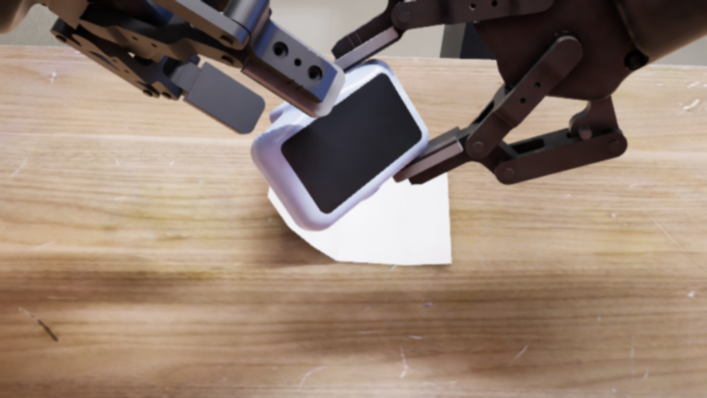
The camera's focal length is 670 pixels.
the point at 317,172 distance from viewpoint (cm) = 29.2
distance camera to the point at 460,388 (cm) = 39.6
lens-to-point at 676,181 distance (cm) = 50.8
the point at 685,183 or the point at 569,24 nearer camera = point at 569,24
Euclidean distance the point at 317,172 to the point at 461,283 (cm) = 18.7
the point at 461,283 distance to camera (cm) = 44.3
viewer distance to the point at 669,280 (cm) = 45.0
